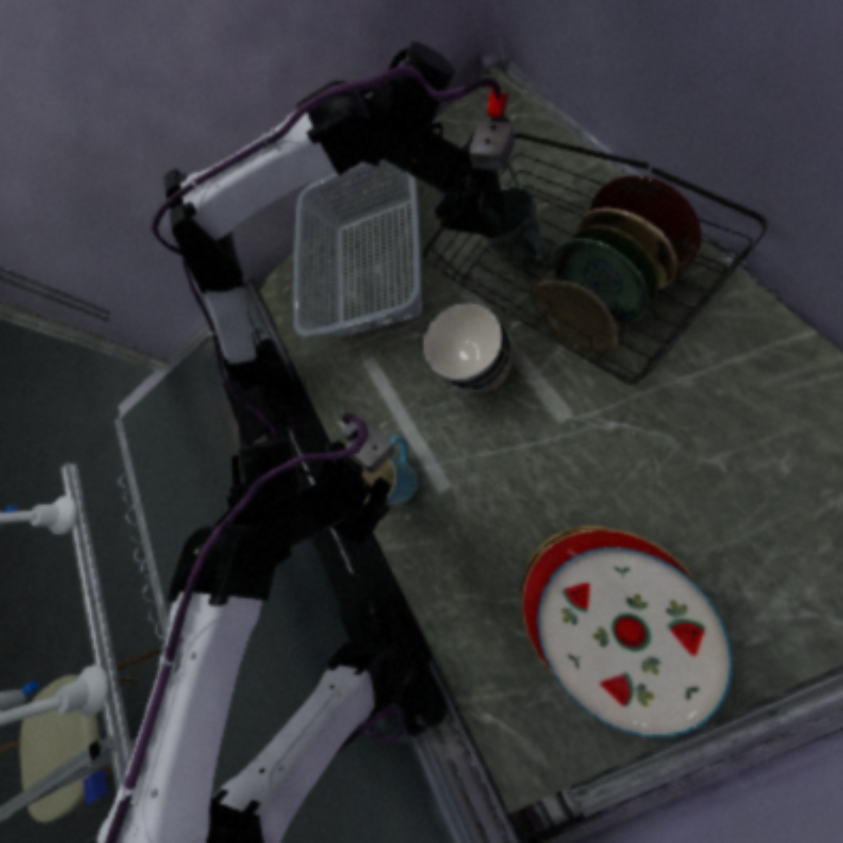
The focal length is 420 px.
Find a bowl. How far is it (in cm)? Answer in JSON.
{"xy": [463, 333], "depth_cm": 67.6}
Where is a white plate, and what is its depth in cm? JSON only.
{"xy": [665, 646], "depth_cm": 49.3}
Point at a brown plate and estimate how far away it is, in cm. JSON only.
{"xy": [575, 299], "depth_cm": 59.2}
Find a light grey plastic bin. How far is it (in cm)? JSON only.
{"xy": [320, 209], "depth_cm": 90.2}
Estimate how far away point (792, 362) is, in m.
0.552
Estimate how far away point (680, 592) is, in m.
0.493
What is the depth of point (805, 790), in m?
0.457
